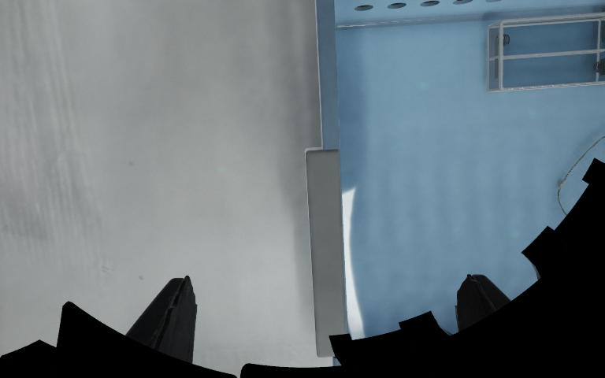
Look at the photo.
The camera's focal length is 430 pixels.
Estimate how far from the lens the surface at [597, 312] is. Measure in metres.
0.015 m
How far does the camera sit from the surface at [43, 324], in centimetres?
24.7 cm
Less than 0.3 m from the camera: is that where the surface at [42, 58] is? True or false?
true
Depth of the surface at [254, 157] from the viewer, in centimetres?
23.2 cm
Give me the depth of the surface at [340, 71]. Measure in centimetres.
22.3 cm
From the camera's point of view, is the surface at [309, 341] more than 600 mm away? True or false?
false
